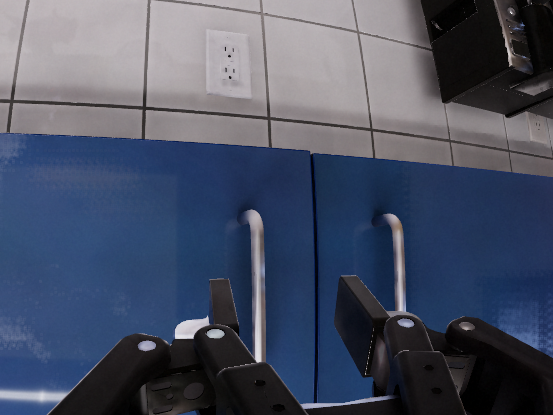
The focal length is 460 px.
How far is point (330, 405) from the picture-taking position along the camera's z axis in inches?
3.79

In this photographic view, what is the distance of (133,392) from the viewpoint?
9.4 centimetres

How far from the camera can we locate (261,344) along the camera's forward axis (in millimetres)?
259

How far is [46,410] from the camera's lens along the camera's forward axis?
23.1 centimetres

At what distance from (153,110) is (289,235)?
43.3 cm

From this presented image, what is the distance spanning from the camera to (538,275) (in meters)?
0.413

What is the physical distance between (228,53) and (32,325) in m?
0.583

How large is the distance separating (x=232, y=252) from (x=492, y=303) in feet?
0.818

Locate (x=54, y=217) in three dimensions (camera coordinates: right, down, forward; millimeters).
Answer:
(-132, 7, 251)

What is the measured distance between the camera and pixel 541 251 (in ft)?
1.376

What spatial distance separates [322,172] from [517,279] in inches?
9.12

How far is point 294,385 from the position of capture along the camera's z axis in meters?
0.295

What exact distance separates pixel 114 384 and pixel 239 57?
0.695m

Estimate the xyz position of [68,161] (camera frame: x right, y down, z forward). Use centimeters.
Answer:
(-12.7, -2.8, 25.9)

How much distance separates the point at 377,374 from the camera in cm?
13.2

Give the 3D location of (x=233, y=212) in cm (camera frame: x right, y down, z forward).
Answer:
(-2.8, 0.3, 29.6)

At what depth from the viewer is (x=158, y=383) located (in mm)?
106

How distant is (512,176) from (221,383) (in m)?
0.410
